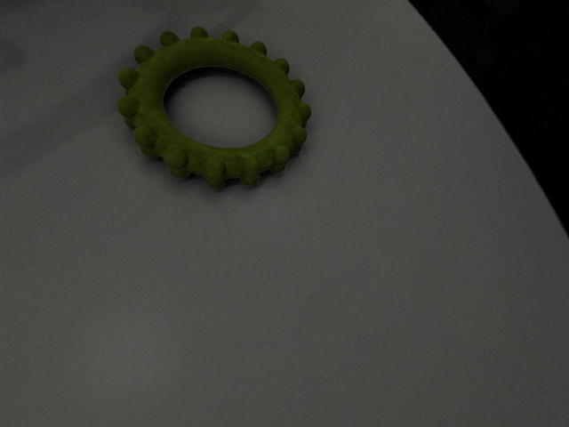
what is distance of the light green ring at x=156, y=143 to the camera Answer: roughly 0.072 m
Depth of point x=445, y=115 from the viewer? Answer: roughly 0.128 m
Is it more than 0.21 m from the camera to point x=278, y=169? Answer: no
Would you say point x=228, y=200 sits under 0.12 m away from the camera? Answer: yes
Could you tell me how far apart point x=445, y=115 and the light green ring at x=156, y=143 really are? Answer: roughly 0.146 m
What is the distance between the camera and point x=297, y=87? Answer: roughly 0.092 m
